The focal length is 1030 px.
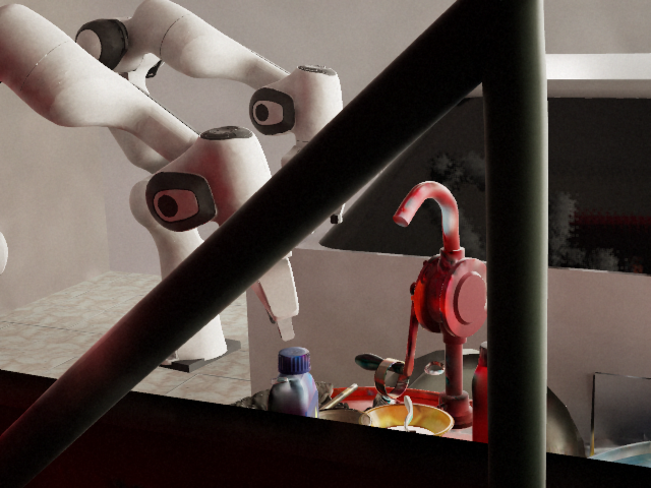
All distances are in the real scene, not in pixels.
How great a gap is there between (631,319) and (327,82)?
1.287 metres

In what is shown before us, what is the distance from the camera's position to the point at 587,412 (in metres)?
2.816

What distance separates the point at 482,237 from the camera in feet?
9.424

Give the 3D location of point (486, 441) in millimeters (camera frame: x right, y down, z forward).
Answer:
(232, 284, 1480)

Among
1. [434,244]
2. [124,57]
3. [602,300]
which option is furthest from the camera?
[434,244]

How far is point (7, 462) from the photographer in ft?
3.759

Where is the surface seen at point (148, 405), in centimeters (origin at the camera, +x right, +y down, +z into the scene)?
(-20.4, 18.6, 118.7)

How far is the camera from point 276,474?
1.180 meters

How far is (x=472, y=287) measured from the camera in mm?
1703

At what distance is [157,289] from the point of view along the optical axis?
39.53 inches

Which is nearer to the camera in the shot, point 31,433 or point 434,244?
point 31,433

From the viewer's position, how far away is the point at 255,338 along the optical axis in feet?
10.532

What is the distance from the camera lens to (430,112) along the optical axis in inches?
32.69

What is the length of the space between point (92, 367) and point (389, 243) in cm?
198.1

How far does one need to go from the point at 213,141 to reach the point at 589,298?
5.408 ft

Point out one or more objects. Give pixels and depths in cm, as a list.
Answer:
- handle [401, 368]: 179.2 cm
- dark red rotary hand pump [452, 308]: 167.9 cm
- metal ring [381, 375]: 179.3 cm

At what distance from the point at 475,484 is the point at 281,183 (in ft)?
1.232

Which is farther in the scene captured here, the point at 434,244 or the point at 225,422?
the point at 434,244
